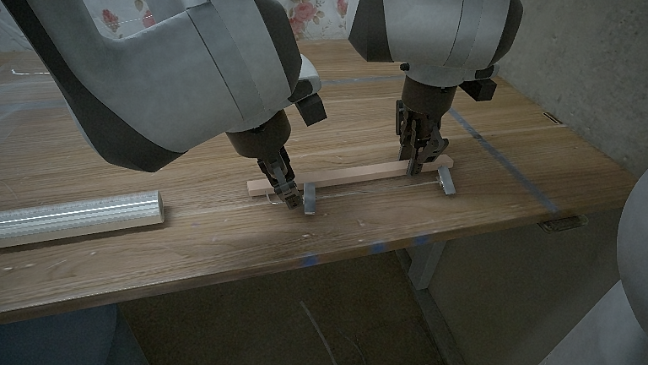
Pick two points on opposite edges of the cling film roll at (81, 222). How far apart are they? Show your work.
Physical size ~ 4.3 cm
Opposite edges: (78, 201), (83, 234)
Apparent size = sqrt((83 - 78)**2 + (234 - 201)**2) = 33 px
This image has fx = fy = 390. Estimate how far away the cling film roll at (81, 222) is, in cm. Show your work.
Depth = focal length * physical size / apparent size = 390 * 4.3 / 33 = 50.8 cm
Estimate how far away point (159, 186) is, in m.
0.606
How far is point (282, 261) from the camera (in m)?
0.518
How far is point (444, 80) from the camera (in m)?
0.525
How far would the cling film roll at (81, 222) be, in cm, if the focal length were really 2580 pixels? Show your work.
Depth = focal length * physical size / apparent size = 2580 * 4.3 / 33 = 336.2 cm
